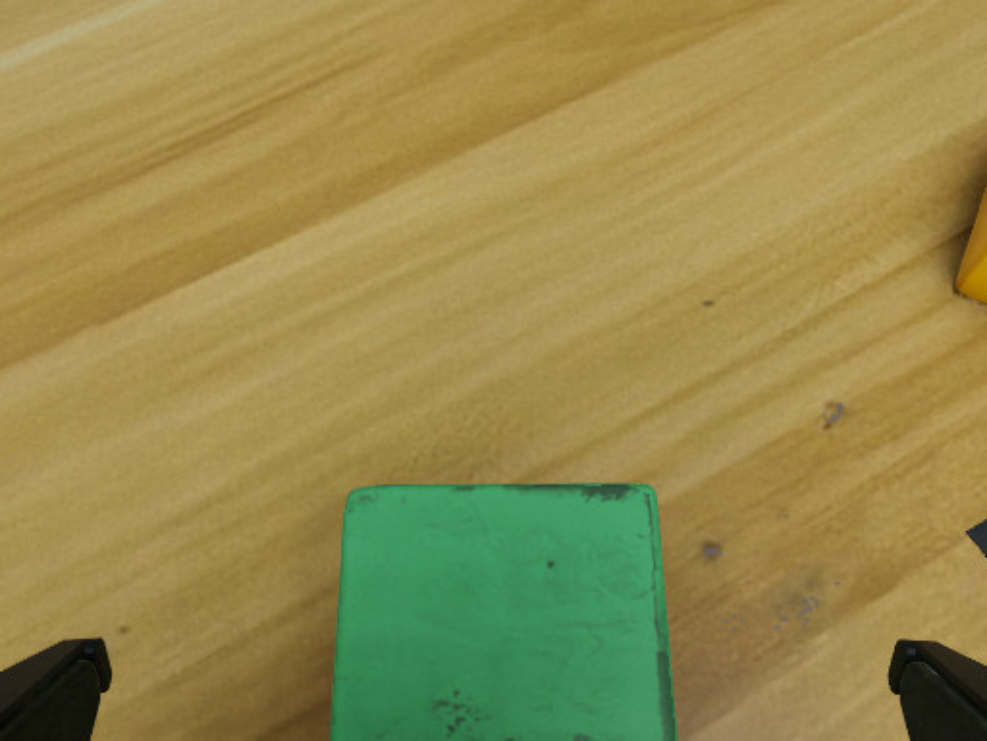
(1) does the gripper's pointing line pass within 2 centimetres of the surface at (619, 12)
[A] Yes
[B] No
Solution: B
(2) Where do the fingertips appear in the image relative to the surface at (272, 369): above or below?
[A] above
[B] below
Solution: B
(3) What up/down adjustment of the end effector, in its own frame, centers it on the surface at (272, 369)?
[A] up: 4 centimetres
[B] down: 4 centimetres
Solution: B
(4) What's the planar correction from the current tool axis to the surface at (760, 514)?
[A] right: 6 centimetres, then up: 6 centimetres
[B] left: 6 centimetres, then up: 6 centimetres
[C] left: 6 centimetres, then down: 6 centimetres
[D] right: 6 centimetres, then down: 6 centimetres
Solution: D
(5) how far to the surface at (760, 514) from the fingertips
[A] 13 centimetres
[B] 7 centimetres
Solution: A
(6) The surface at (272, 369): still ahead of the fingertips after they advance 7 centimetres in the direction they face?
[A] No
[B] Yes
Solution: B
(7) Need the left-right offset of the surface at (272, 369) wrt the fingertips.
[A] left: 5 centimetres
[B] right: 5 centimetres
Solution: A
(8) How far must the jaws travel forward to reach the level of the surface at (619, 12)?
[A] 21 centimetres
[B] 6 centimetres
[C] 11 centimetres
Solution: A
